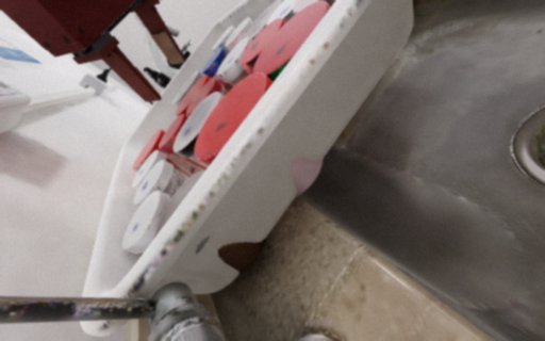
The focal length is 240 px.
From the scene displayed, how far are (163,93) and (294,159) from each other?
1.177 feet

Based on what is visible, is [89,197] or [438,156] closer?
[438,156]

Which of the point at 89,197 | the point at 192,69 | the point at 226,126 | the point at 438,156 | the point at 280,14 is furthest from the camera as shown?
the point at 192,69

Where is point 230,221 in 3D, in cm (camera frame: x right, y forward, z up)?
(-2.1, 11.5, -2.5)

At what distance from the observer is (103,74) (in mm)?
805

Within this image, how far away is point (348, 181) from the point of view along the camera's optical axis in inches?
10.26

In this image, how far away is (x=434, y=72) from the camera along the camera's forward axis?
26.0 cm

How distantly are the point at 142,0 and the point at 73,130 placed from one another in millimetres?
250

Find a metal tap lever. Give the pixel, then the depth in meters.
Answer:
[137,309], 0.084 meters

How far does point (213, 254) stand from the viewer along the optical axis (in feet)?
0.386

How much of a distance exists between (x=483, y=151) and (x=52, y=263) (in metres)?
0.324

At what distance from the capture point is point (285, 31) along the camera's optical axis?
5.56 inches

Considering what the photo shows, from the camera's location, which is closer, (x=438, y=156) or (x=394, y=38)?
(x=394, y=38)

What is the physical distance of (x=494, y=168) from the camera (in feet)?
0.594

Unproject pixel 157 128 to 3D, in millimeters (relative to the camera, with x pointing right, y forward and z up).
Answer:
(-199, 406, 72)

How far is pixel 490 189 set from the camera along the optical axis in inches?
6.92

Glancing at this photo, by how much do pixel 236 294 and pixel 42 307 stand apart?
92 mm

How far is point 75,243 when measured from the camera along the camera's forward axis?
17.5 cm
